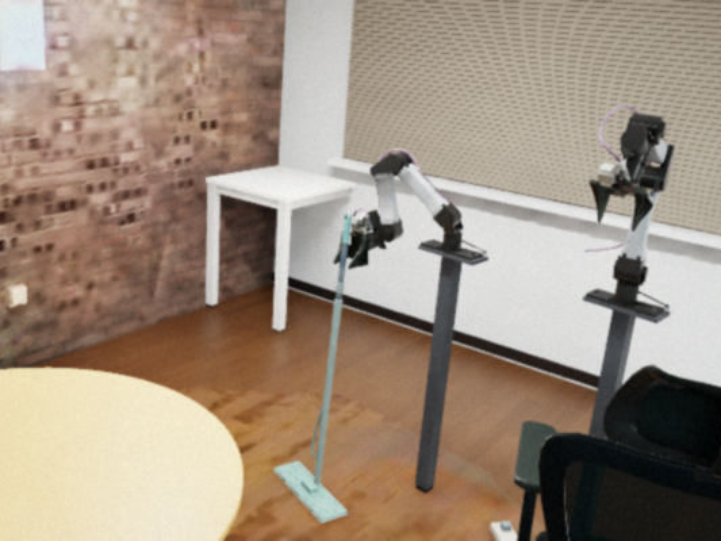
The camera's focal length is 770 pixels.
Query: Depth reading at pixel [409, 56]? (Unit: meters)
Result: 4.01 meters
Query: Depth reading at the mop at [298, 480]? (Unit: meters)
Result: 2.88 meters
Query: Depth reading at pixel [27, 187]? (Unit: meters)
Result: 3.36 meters
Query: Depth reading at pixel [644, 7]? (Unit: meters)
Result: 3.31 meters
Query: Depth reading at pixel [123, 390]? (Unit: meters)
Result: 1.95 meters
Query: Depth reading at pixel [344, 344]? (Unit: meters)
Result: 4.14 meters
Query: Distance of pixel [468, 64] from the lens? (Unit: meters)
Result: 3.83 meters
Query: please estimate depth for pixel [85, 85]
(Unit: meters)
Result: 3.48 meters
